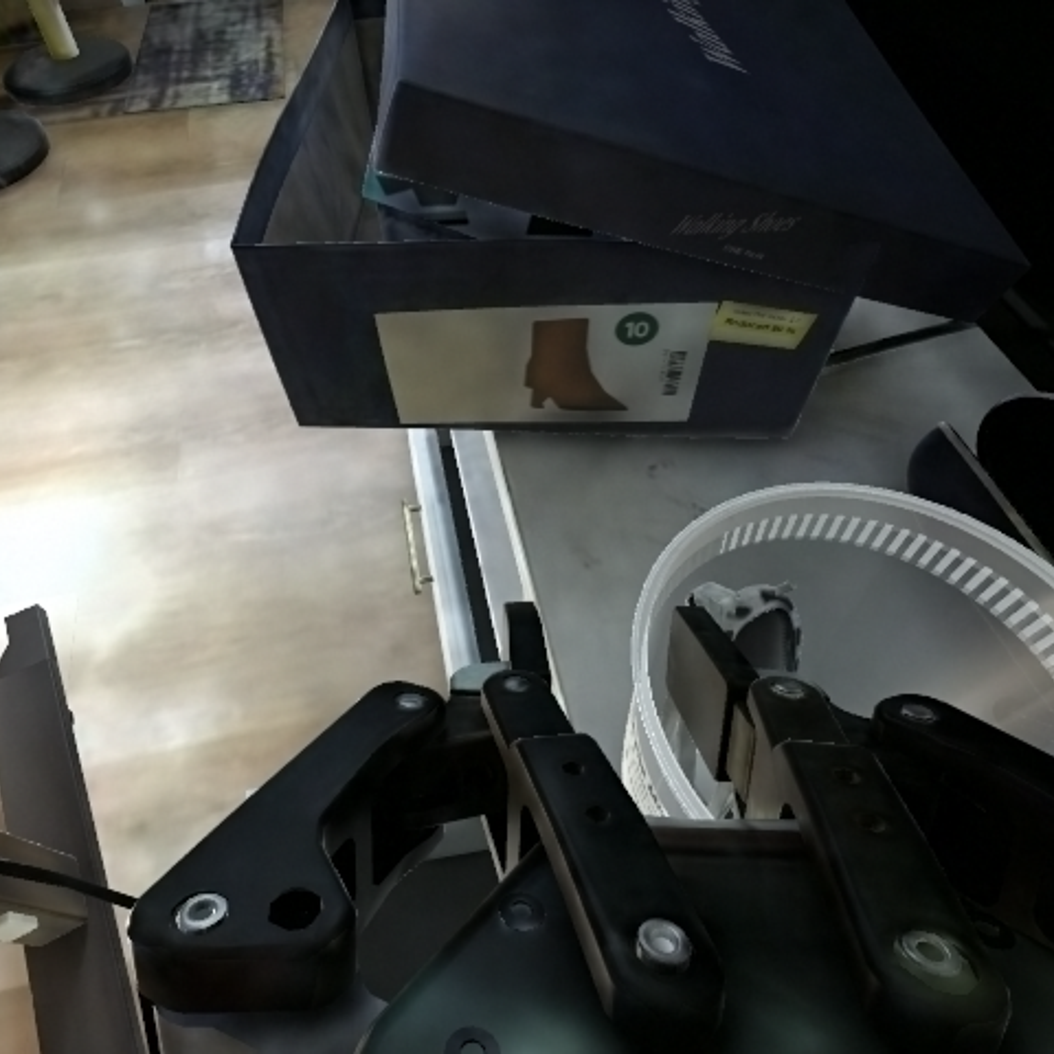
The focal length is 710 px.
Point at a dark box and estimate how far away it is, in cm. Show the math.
Pixel: (492, 365)
Edges: (254, 170), (792, 430)
Span in pixels = √((792 - 254)² + (430 - 170)²) = 598 px
Actual span ≈ 30.6 cm
Depth = focal length × actual span / span in pixels = 710 × 30.6 / 598 = 36.3 cm
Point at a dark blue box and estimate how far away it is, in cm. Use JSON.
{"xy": [716, 141], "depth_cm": 27.1}
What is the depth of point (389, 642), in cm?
99.8
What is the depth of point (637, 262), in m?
0.297
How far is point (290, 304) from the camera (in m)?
0.330
